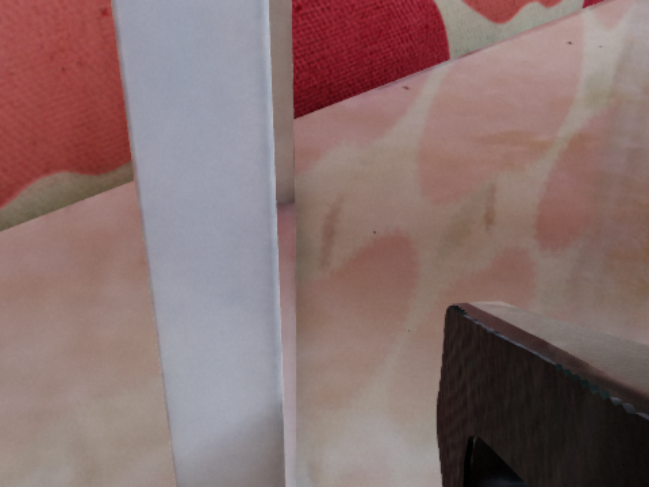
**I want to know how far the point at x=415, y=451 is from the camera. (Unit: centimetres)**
20.2

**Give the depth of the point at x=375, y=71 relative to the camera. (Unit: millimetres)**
438

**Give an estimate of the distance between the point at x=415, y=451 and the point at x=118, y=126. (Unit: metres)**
0.192

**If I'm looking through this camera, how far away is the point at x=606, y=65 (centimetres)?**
43.7

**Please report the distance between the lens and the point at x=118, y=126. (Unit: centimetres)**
33.2

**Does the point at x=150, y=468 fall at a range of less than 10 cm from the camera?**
No.

